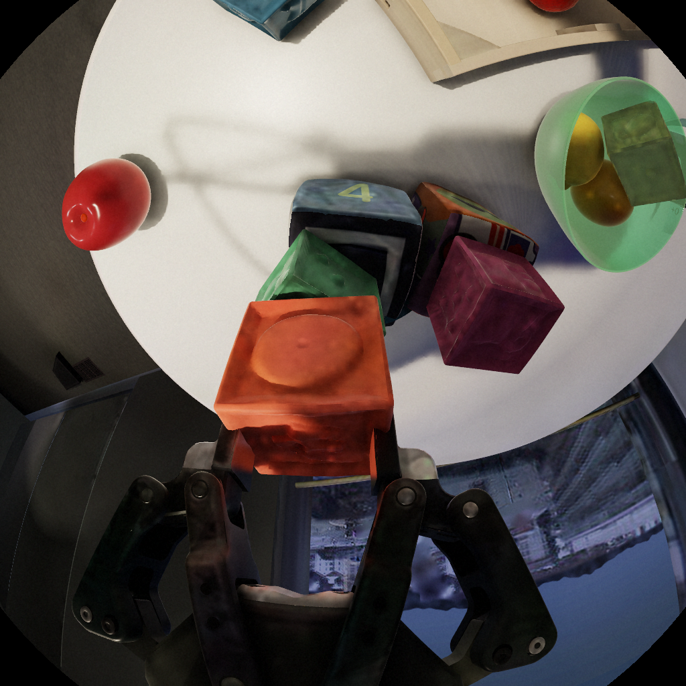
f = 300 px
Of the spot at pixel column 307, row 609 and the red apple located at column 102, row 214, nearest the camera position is the spot at pixel column 307, row 609.
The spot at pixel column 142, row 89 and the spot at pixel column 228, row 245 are 16.5 centimeters apart.
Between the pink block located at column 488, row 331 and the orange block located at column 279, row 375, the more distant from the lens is the pink block.
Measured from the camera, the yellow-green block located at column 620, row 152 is 10.4 centimeters away.
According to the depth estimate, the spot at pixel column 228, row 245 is 24.2 centimeters from the camera.
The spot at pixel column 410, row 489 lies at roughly 7.3 centimeters from the camera.
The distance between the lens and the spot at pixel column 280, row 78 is 14.7 centimeters.
